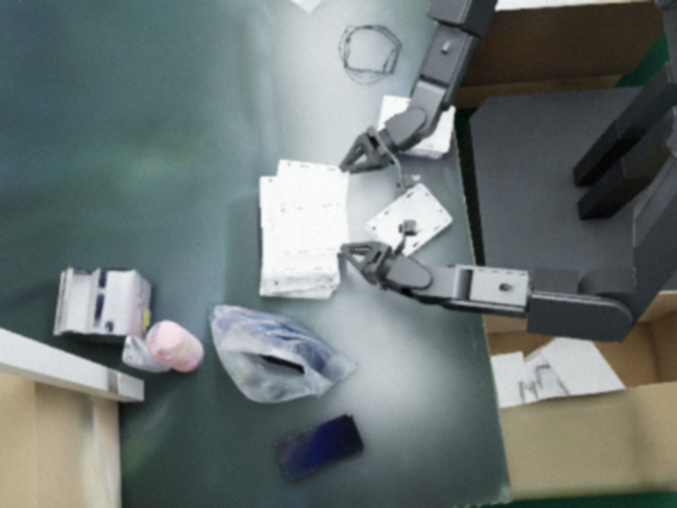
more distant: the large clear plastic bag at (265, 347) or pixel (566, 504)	pixel (566, 504)
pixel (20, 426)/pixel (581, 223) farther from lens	pixel (581, 223)
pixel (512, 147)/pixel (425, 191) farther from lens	pixel (512, 147)
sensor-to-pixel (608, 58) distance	2.26 m
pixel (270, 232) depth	1.60 m
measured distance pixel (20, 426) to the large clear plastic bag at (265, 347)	0.44 m
